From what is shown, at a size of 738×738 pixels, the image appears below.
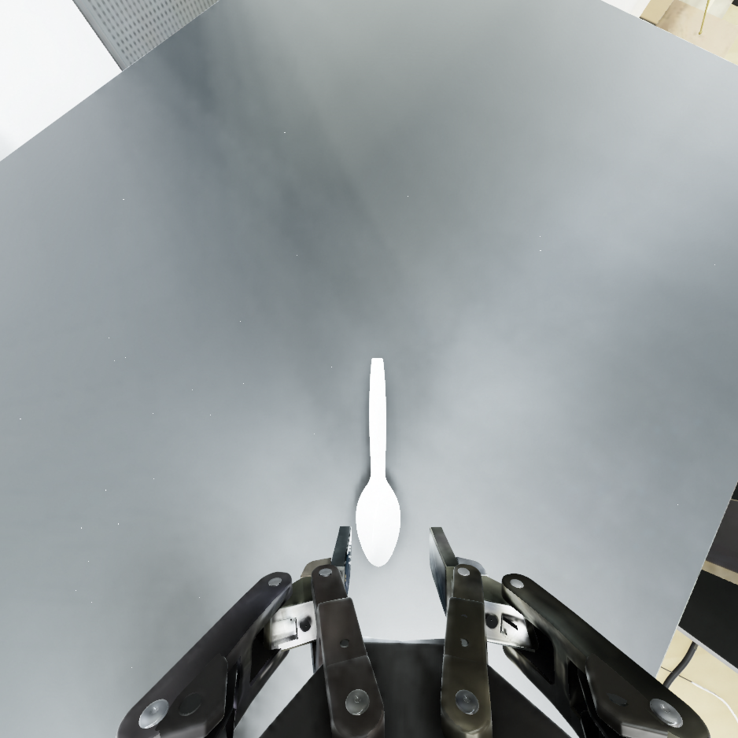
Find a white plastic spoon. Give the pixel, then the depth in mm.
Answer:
(379, 507), 217 mm

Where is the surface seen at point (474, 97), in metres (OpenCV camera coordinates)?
(0.114, -0.296, 0.295)

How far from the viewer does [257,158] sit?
280 millimetres

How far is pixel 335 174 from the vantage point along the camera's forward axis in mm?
276

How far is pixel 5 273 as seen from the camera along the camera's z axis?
0.26 meters

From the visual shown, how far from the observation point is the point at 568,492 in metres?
0.22

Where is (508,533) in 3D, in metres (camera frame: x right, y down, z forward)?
(0.103, 0.119, 0.215)

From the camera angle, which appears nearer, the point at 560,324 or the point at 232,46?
the point at 560,324

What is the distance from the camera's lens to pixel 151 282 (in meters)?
0.26

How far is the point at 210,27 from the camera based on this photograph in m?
0.32

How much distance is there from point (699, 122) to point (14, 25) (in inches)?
39.01

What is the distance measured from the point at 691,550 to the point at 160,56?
67.6 cm

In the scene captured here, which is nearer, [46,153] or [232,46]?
[46,153]

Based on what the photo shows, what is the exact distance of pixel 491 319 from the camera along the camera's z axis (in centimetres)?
24.6

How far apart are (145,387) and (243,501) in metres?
0.12

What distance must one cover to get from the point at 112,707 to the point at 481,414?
12.33 inches

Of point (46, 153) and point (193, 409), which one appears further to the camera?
point (46, 153)

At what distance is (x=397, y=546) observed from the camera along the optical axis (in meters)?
0.21
